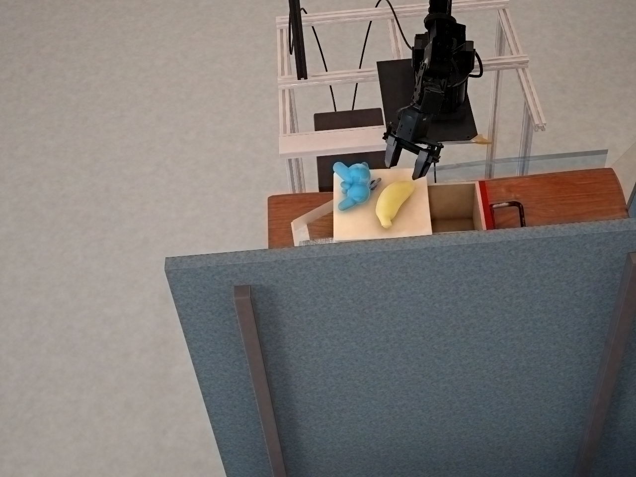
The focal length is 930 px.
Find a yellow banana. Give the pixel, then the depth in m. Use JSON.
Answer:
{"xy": [392, 195], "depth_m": 1.432}

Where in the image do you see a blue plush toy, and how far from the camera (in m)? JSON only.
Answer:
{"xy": [352, 186], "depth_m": 1.449}

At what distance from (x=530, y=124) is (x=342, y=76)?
0.387m

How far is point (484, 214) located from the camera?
4.764 ft

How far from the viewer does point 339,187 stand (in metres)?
1.494

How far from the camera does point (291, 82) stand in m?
1.856

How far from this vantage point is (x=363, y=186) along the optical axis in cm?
144.6

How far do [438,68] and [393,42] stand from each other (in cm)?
61.7

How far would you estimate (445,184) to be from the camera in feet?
4.934

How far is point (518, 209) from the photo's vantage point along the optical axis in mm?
1571

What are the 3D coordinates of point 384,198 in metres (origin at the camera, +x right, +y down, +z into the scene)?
(0.103, -0.061, 1.430)

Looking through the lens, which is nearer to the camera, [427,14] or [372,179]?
[372,179]

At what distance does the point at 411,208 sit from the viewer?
4.755 ft

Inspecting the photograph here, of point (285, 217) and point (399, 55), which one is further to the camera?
point (399, 55)

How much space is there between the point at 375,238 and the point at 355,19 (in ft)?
2.473

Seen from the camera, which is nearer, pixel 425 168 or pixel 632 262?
pixel 632 262

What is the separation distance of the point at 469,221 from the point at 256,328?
50.8 centimetres

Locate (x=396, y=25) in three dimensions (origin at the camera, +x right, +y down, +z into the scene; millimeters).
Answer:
(167, -456, 1989)

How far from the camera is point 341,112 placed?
2165 millimetres
